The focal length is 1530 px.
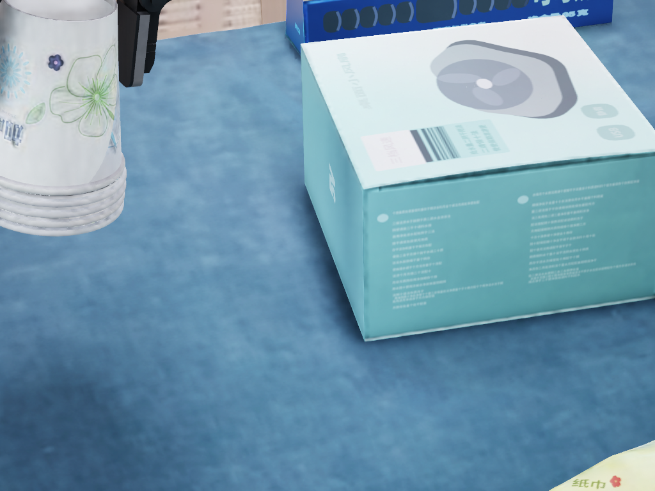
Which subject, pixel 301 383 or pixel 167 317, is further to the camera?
pixel 167 317

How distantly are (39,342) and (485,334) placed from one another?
0.233 meters

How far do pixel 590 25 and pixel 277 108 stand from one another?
0.251 m

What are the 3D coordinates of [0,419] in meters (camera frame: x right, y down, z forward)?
(-0.160, 0.085, 0.749)

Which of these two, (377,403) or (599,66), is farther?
(599,66)

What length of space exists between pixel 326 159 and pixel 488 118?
0.316 feet

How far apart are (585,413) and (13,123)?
304 mm

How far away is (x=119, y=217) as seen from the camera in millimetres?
902

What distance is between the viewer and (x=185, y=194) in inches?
36.33

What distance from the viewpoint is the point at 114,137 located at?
2.326 ft

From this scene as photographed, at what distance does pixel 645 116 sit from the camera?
0.989 meters

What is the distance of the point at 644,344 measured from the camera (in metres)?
0.786

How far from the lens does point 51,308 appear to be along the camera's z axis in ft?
2.711

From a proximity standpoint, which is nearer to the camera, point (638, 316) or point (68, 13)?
point (68, 13)

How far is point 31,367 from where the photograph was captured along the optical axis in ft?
2.569

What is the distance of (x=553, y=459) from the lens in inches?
28.11

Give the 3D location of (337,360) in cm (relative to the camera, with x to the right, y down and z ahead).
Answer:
(0.5, 5.9, 78.2)
